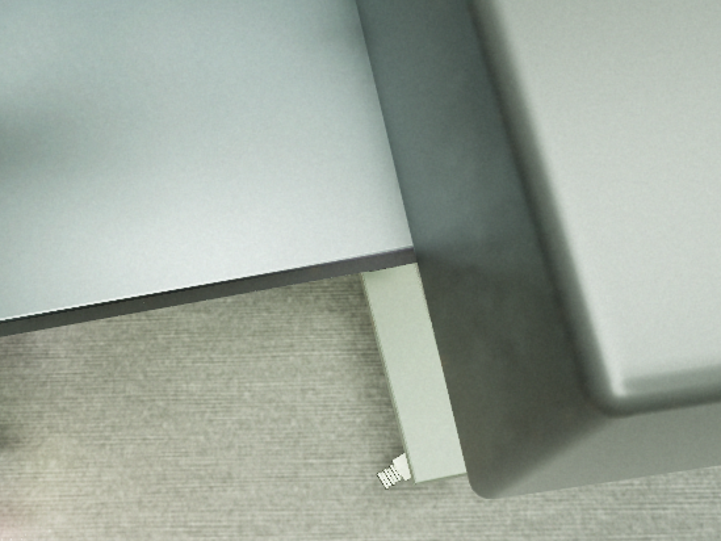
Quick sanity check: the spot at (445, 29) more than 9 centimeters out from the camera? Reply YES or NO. YES
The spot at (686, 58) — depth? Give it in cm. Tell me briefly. 20.1 centimeters from the camera.
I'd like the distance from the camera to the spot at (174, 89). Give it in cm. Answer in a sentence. It's about 33.9 centimeters away.
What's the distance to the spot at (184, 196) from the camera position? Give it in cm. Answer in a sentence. That's 32.4 centimeters.
